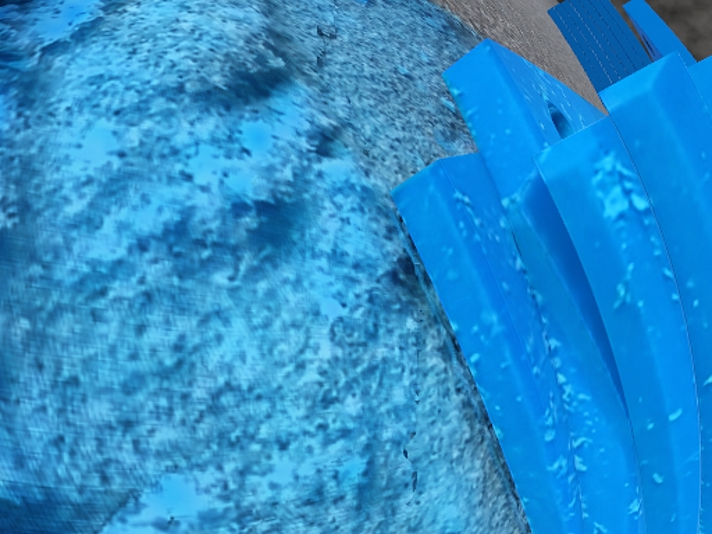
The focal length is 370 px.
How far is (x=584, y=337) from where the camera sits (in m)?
0.151

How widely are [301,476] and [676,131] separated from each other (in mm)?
189

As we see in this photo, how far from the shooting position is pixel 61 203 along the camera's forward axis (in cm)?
9.5

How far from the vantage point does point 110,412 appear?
3.64 inches

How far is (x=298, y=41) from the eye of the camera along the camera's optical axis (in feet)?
0.642

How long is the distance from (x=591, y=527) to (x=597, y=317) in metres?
0.140

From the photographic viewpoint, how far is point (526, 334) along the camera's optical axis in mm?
157

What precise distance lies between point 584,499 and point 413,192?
204mm

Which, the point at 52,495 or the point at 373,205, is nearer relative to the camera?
the point at 52,495

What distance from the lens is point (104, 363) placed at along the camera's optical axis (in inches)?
3.78

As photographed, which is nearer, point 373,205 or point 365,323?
point 365,323

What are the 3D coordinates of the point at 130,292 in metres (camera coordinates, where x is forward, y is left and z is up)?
(0.107, 0.076, -0.009)

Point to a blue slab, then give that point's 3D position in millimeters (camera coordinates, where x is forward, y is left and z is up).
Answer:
(591, 195), at (116, -88, 27)

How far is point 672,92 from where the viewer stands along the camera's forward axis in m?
0.081

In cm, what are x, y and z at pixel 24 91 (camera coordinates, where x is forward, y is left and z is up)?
(8.8, 12.7, 6.7)

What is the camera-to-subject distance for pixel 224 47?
0.485 feet

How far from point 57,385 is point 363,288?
0.435 ft
